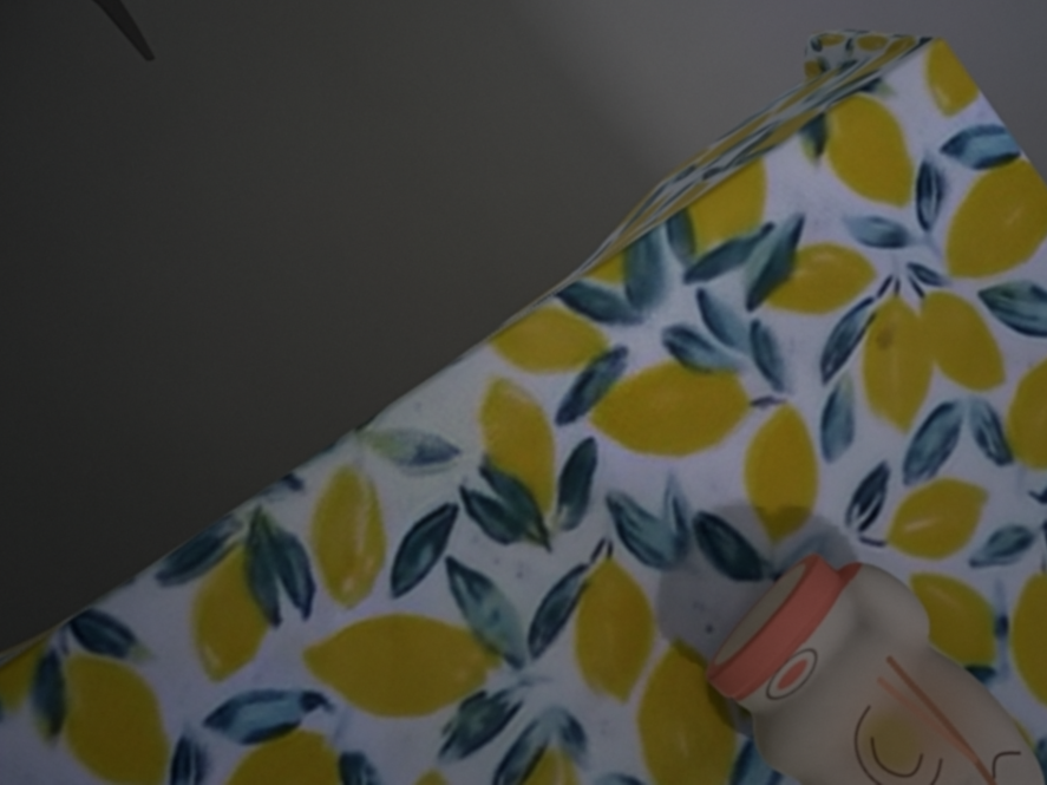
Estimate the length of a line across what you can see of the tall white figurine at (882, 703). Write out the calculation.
Actual size ~ 9.0 cm
Opposite edges: (789, 776), (944, 655)
Size in pixels = sqrt((944 - 789)**2 + (776 - 655)**2) = 197 px
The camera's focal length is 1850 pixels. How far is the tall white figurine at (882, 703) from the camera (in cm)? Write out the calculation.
Distance from the camera = focal length * actual size / size in pixels = 1850 * 9.0 / 197 = 84.5 cm
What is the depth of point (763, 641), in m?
0.830
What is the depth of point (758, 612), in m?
0.866
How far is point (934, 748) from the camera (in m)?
0.831
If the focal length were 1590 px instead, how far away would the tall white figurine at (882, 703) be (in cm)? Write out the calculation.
Distance from the camera = focal length * actual size / size in pixels = 1590 * 9.0 / 197 = 72.6 cm
